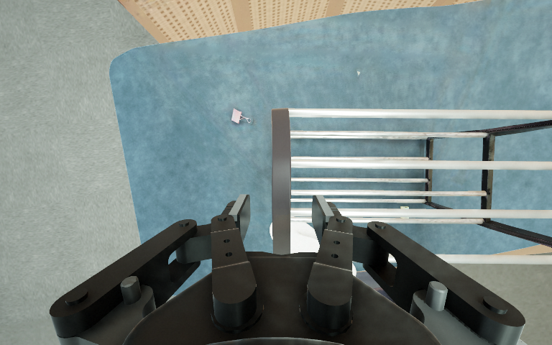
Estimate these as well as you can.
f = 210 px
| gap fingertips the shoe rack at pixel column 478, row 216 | 247 mm |
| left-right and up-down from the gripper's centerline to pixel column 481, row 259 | right: 234 mm and down: 95 mm |
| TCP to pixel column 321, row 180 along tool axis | 415 mm |
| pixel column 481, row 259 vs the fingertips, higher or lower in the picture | lower |
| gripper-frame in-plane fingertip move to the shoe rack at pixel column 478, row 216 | right: 228 mm and down: 46 mm |
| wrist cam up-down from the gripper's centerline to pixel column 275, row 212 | down: 13 mm |
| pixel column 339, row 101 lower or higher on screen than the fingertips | higher |
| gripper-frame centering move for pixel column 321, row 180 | right: 113 mm and down: 101 mm |
